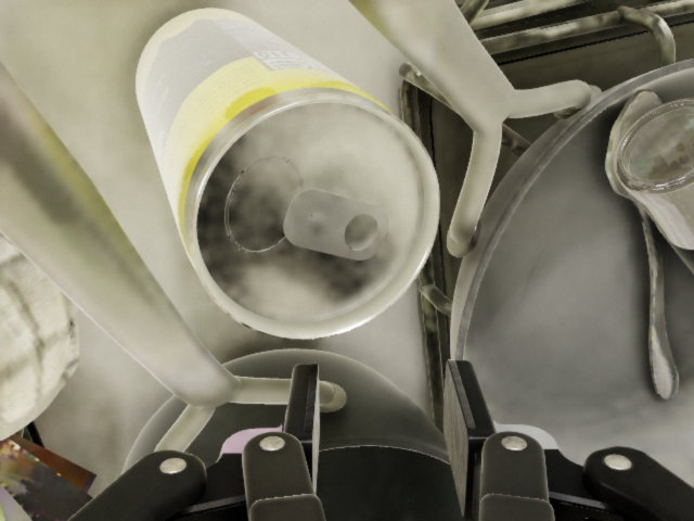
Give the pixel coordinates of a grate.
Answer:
(666, 48)

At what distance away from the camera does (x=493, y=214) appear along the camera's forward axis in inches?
10.19

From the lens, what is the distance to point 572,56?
0.33m

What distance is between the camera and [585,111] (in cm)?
24.9

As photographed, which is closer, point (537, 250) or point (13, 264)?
point (13, 264)

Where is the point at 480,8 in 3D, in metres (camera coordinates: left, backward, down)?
(-0.048, -0.266, -0.090)

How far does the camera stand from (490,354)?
329 millimetres

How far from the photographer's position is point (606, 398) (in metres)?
0.36

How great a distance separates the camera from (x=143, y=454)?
29.8cm

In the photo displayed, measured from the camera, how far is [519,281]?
12.53 inches

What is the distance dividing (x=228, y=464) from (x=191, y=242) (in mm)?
45

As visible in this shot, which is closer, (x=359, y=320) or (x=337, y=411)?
(x=359, y=320)

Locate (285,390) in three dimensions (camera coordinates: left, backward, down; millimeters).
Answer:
(20, -248, 43)

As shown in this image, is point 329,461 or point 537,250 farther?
point 329,461

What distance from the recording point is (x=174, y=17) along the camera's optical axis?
26.1 cm

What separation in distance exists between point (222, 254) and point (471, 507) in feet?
0.25

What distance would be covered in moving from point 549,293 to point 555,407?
6.3 centimetres

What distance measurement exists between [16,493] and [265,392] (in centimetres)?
11.2
